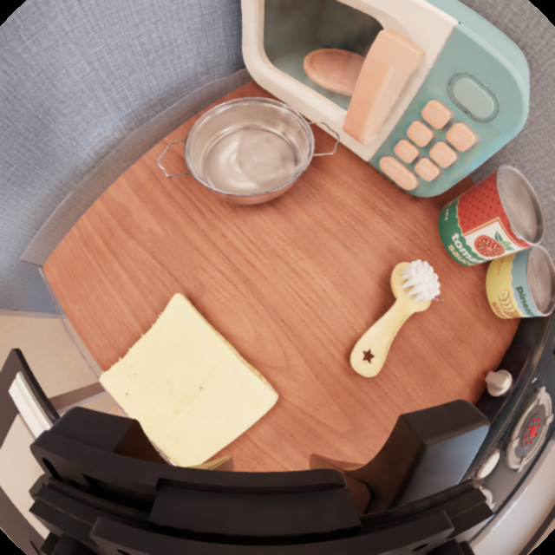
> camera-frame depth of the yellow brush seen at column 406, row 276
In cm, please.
The depth is 17.1 centimetres.
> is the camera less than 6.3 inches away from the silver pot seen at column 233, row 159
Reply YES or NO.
NO
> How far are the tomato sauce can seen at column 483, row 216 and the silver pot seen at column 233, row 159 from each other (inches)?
Approximately 8.1 inches.
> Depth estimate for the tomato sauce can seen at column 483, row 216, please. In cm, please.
Somewhere near 14.3 centimetres.
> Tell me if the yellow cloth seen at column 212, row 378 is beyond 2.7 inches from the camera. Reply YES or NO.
YES
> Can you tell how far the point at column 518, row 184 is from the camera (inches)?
5.3 inches or so.
